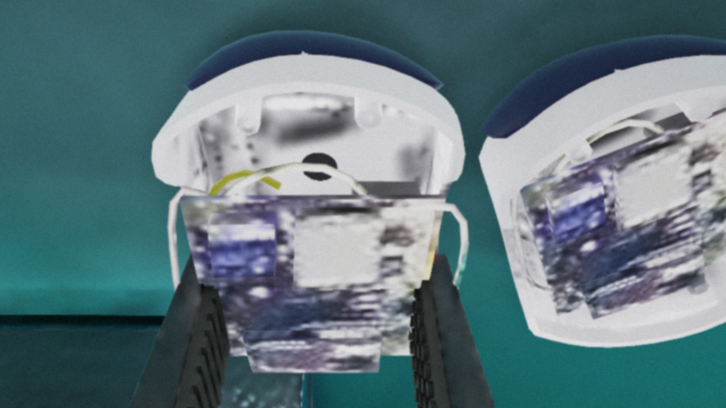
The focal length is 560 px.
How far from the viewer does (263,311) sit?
12.7 cm

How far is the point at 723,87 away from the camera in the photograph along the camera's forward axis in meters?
0.112

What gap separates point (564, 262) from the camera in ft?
0.500

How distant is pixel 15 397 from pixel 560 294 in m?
0.171

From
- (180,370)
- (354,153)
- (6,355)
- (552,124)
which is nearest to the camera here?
(180,370)

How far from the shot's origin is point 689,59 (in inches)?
4.83

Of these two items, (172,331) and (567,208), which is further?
(567,208)

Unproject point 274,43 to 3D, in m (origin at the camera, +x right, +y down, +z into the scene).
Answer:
(-0.019, -0.035, 0.122)

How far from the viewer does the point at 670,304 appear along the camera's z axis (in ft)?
0.567

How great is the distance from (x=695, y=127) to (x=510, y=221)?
4.7 centimetres

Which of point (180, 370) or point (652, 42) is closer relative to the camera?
point (180, 370)

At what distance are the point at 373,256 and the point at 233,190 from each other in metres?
0.031

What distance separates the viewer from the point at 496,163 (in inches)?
5.37

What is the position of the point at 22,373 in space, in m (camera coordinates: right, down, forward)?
(-0.113, 0.056, 0.182)

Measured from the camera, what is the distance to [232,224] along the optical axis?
10.4 centimetres

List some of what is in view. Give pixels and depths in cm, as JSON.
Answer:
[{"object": "wired component", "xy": [307, 277], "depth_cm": 11.7}]

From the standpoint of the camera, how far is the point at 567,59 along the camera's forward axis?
13.6 centimetres

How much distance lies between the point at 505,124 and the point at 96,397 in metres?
0.150
